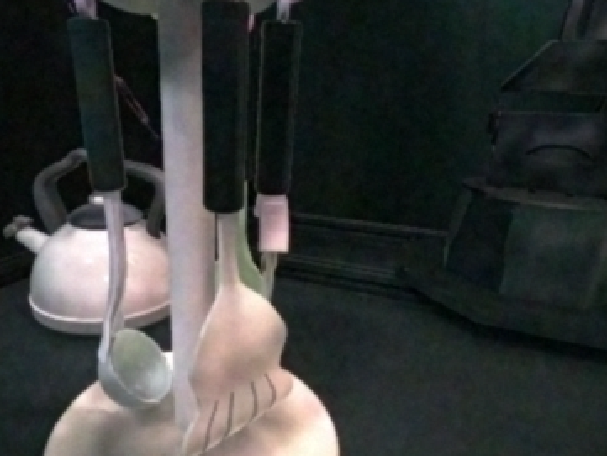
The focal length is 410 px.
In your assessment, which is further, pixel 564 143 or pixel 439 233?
pixel 439 233

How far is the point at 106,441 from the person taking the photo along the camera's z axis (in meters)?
0.17

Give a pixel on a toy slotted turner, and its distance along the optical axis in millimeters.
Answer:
(241, 332), 139 millimeters

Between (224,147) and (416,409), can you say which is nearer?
(224,147)

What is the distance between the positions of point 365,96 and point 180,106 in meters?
0.44

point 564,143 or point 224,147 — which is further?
point 564,143

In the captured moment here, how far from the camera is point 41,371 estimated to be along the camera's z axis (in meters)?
0.22

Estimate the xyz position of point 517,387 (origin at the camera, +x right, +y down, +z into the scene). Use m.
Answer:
(0.126, 0.098, 0.264)

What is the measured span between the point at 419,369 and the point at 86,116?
0.24m

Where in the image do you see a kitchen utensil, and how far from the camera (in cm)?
[278, 118], 14.8 cm

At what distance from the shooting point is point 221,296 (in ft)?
0.44

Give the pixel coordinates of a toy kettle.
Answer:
(79,259)

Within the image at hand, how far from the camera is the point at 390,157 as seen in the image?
57.5 centimetres

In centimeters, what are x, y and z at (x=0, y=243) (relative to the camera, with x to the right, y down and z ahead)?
(-28.7, 1.4, 34.5)

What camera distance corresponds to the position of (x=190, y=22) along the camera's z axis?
13.3 centimetres

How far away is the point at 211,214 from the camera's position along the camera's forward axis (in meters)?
0.16

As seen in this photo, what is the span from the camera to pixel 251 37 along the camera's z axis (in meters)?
0.17

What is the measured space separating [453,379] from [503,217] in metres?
0.13

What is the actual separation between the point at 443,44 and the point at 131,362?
508mm

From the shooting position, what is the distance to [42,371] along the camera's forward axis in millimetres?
224
